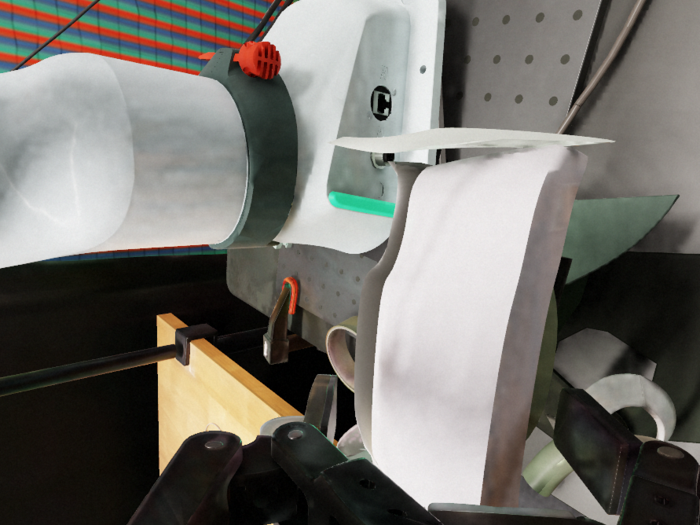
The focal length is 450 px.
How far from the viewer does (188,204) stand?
10.51 inches

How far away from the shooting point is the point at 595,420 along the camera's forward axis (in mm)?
126

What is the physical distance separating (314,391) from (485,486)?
0.192 feet

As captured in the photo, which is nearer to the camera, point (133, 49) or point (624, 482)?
point (624, 482)

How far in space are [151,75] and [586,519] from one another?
283mm

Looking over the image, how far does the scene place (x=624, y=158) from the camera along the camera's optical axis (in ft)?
0.961

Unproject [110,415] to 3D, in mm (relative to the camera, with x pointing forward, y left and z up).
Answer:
(945, 516, -333)

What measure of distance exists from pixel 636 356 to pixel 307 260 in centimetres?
33.8

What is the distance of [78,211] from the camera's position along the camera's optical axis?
0.241 m

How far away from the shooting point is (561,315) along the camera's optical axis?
0.296 m

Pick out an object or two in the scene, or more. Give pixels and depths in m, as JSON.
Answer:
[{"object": "white curved shell", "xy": [500, 242], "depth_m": 0.124}]

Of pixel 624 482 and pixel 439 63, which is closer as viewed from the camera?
pixel 624 482

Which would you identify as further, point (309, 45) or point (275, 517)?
point (309, 45)

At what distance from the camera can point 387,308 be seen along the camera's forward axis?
0.165 metres

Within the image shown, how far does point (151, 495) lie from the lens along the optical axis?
0.276 ft

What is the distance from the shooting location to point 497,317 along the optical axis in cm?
11.9

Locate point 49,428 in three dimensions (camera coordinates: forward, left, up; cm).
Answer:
(86.8, 59.6, -33.3)

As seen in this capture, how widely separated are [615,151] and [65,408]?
3.359ft
